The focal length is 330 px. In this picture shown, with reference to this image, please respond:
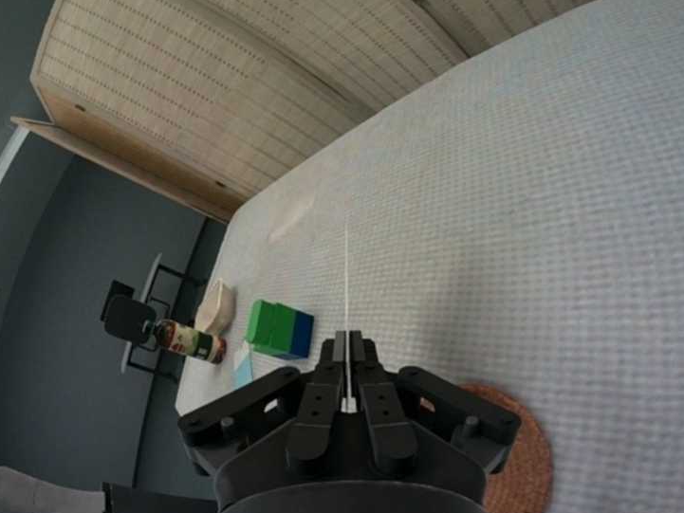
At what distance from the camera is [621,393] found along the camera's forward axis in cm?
15.1

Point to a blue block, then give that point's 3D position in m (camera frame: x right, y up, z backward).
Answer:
(301, 349), at (-0.056, -0.128, -0.442)

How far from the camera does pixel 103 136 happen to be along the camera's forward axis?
106.9 centimetres

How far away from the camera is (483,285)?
28.1 cm

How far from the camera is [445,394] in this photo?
11.8cm

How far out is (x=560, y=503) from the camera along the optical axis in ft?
0.48

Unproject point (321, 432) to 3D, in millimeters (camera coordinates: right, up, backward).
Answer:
(-6, -53, -90)

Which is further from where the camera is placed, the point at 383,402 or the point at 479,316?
the point at 479,316

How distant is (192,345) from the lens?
2.135 feet

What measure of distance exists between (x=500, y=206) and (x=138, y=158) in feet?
4.81

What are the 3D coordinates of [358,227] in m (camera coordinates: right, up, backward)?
(0.024, 0.043, -0.481)

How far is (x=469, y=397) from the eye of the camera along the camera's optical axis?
115mm

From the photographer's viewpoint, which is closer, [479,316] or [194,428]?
[194,428]

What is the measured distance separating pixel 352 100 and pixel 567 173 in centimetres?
88.6

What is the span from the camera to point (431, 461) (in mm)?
86

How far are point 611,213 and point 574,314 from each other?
8.8 cm

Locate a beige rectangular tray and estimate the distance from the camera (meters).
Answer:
(219,303), 0.720 meters

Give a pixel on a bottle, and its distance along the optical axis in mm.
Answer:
(208, 352), 671 mm

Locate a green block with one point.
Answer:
(273,334)

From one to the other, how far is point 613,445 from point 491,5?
0.72 meters

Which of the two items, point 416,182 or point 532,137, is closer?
point 532,137
